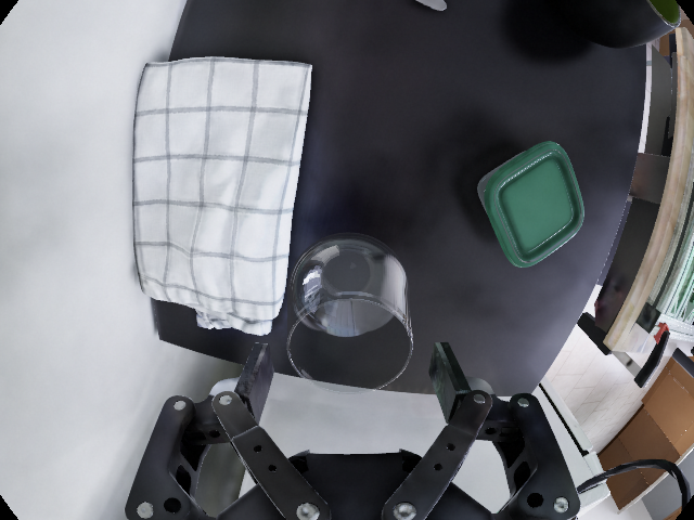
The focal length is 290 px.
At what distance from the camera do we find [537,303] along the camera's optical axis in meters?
0.267

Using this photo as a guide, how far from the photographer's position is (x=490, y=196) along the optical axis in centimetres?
18.9

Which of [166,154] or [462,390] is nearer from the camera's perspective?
[462,390]

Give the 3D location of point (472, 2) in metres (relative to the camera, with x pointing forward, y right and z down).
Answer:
(0.160, 0.107, -0.220)

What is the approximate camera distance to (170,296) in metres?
0.228

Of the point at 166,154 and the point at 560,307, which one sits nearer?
the point at 166,154

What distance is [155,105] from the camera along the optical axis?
0.171 meters

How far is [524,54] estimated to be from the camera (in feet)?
0.575

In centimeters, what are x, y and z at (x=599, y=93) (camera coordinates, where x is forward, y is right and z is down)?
(18.0, 25.9, -17.1)

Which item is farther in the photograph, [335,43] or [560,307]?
[560,307]

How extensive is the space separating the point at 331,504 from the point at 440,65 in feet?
0.883

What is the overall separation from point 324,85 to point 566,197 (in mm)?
217

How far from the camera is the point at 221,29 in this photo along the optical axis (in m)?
0.171

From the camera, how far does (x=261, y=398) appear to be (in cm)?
12.0

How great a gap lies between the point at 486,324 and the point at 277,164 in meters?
0.253

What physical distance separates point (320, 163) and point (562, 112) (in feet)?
0.763

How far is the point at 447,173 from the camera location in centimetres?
21.9

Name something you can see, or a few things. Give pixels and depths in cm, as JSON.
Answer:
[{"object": "white checked towel", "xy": [201, 169], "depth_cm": 20.2}, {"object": "green square container", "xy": [532, 206], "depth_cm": 19.2}, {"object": "clear drinking glass", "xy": [368, 291], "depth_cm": 14.4}]
